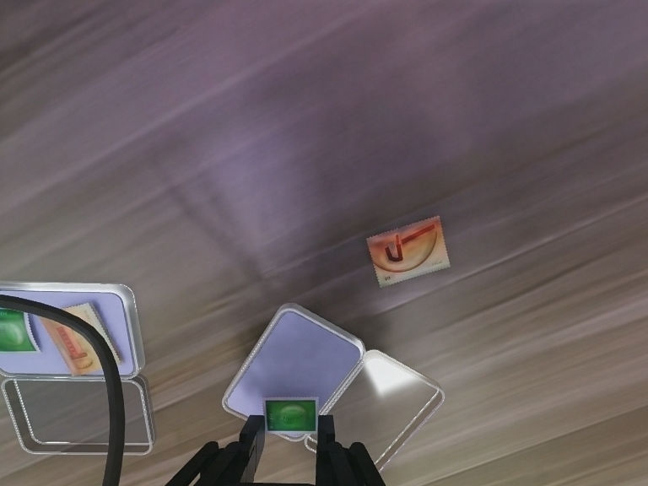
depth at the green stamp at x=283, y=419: 14.4 cm
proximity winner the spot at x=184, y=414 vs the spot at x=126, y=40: The spot at x=126, y=40
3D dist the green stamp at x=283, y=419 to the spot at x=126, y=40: 19.9 cm
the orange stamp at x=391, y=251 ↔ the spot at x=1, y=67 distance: 20.3 cm
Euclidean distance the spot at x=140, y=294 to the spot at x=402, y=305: 15.0 cm
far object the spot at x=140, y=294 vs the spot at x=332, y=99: The spot at x=140, y=294
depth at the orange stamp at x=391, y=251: 14.5 cm
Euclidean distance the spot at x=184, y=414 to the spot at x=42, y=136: 17.5 cm
